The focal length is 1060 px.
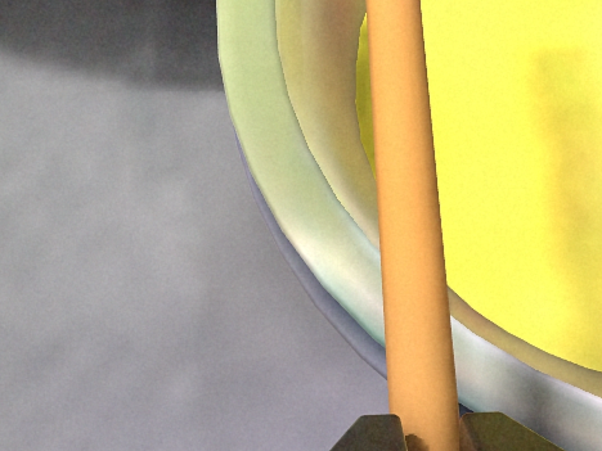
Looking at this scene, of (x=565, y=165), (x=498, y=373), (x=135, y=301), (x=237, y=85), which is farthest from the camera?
(x=135, y=301)

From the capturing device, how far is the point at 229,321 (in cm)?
22.4

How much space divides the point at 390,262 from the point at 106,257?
12.5 cm

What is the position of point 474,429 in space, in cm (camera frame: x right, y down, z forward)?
(1.6, 1.9, 9.9)

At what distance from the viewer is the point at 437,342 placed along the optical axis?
11.3 centimetres

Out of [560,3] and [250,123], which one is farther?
[560,3]

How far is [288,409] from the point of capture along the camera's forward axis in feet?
0.708

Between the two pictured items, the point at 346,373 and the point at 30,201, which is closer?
the point at 346,373

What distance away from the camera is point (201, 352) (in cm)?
22.2

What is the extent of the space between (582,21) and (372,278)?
9.1cm

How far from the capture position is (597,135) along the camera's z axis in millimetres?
208

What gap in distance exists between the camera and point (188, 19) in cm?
25.7

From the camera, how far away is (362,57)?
0.702 feet

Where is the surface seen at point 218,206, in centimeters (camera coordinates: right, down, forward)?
(-1.8, -0.4, 23.6)

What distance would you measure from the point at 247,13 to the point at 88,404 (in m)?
0.090

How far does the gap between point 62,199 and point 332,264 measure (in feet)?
0.330

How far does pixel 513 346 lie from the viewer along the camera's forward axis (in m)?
0.189
